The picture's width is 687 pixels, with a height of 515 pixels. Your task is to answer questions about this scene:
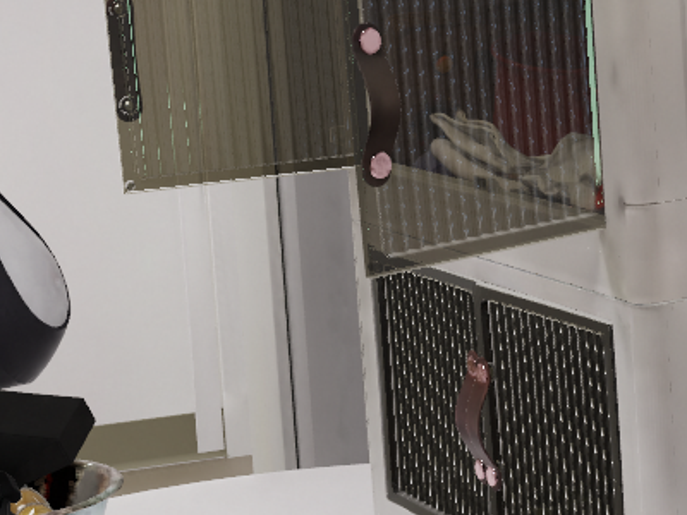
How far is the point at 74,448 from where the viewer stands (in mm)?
1463

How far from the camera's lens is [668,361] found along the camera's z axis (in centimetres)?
156.0

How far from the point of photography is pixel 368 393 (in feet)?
6.512

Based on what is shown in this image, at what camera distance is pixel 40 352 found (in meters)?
1.373

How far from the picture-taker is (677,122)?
60.63 inches

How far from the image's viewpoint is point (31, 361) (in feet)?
4.498

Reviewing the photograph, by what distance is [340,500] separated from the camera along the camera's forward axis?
215.7 centimetres

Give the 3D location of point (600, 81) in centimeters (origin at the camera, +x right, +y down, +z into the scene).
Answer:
(16.0, -11.0, 155.4)

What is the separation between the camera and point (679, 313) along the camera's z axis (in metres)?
1.558

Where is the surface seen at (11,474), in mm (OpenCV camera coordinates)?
(-193, 126, 1456)

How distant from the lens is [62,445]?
145.2cm

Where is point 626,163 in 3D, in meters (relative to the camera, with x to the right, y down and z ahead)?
(0.175, -0.058, 1.540)
